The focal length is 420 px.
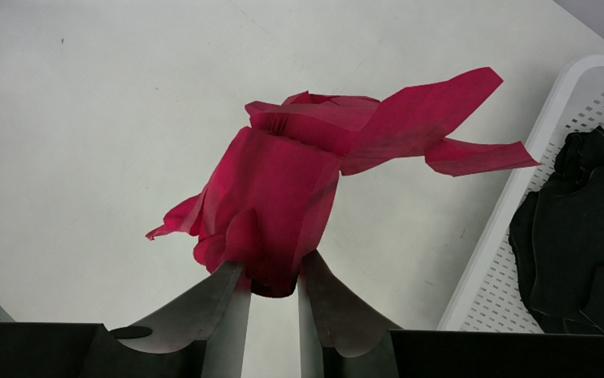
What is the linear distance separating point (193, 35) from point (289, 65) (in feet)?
0.408

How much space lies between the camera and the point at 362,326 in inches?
3.06

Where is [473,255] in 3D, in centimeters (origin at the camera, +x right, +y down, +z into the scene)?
(15.3, 6.0, 37.6)

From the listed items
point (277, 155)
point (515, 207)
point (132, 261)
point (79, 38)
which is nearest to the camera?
point (277, 155)

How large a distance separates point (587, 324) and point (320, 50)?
15.79 inches

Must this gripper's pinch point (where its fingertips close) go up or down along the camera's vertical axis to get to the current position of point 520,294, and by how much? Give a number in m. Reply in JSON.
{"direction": "down", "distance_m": 0.097}

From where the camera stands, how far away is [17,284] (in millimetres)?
488

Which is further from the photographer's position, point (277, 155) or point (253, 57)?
point (253, 57)

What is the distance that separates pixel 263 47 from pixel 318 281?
45.6 centimetres

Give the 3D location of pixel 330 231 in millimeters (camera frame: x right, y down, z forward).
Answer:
(33, 49, 485)

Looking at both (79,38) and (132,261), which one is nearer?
(132,261)

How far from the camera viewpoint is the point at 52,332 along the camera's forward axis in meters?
0.032

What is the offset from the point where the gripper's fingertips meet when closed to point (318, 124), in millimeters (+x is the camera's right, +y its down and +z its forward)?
(15, -40, -5)

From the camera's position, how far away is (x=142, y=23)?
0.522 meters

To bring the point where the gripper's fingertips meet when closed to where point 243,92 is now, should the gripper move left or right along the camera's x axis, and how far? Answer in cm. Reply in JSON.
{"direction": "left", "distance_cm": 6.1}

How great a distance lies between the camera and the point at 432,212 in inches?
19.04

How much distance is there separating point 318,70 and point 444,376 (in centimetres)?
50.3

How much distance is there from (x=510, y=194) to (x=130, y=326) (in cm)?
36.8

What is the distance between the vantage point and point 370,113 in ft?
0.440

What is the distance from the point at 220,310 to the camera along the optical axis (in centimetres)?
8.7

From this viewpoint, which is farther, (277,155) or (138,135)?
(138,135)

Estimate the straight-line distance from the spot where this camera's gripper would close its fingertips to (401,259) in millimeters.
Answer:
363

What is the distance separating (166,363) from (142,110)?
0.503m

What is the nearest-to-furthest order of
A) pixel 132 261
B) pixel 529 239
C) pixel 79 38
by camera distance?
pixel 529 239 → pixel 132 261 → pixel 79 38

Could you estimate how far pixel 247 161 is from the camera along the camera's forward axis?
0.155 metres

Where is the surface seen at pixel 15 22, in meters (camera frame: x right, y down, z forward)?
(-0.360, -0.209, 0.527)

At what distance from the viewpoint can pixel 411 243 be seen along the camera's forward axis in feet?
1.575
